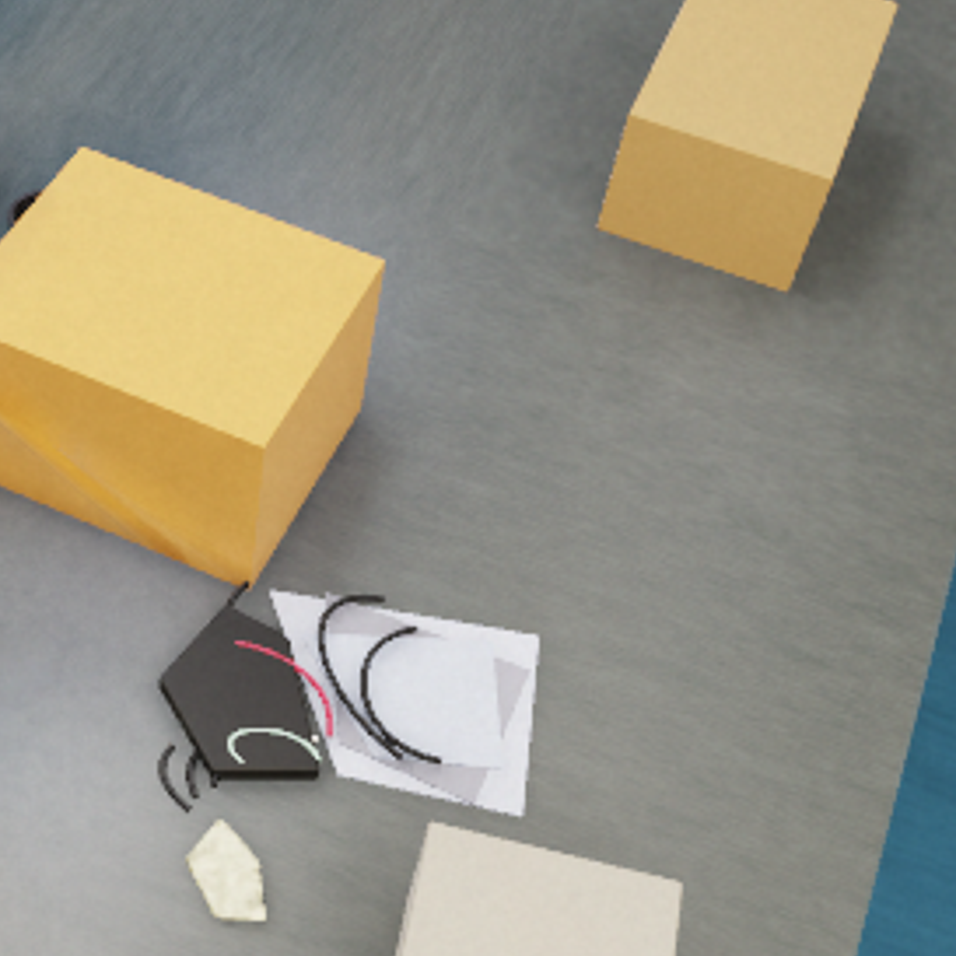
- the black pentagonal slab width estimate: 11 centimetres
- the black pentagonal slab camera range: 160 centimetres
